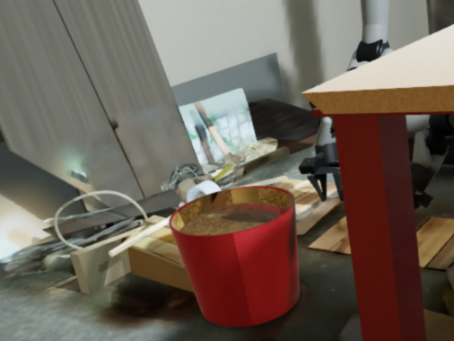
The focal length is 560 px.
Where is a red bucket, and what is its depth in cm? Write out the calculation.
Pixel: (233, 224)
Opposite edges: (183, 261), (297, 252)
Span in the image = sqrt((297 - 183)**2 + (261 - 252)**2) = 114 px
Physical span ~ 20.3 cm
Distance = focal length * physical span / span in the image = 560 * 20.3 / 114 = 99.7 cm
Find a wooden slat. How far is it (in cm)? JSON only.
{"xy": [327, 206], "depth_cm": 137.4}
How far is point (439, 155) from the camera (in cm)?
122.6
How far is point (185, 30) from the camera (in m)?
1.98
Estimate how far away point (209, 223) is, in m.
1.05
